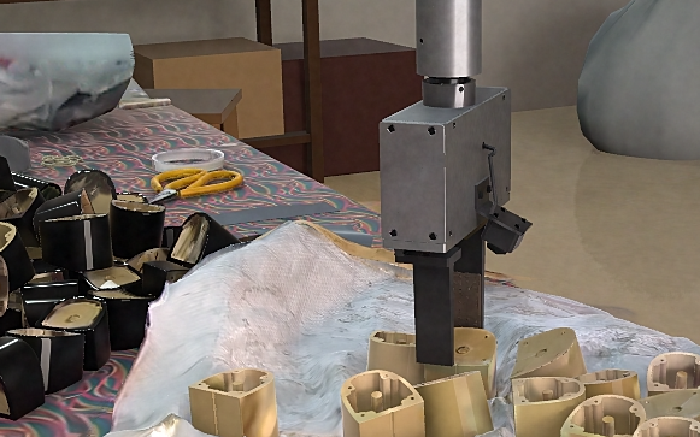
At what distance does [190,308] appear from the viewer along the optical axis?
1026 millimetres

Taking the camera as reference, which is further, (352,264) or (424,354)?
(352,264)

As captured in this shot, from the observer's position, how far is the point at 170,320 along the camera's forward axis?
1011mm

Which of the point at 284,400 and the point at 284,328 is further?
the point at 284,328

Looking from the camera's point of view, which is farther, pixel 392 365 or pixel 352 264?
pixel 352 264

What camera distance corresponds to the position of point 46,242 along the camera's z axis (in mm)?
1174

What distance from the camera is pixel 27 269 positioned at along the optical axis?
44.46 inches

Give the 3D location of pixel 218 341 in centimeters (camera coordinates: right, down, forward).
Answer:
(-9.3, 8.7, 100.3)

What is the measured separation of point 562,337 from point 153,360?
0.921 ft

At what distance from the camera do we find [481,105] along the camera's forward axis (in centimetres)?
93.8

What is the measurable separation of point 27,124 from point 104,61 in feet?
0.45

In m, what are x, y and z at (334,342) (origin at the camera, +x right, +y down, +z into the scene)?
(-0.012, 0.096, 1.084)

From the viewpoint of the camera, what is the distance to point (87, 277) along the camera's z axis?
3.854 ft

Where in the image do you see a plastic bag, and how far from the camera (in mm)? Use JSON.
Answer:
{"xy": [74, 88], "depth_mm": 1923}

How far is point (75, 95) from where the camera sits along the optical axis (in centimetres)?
193.5

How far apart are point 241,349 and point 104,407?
0.10m

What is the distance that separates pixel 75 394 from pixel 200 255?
184 millimetres

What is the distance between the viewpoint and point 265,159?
5.834 feet
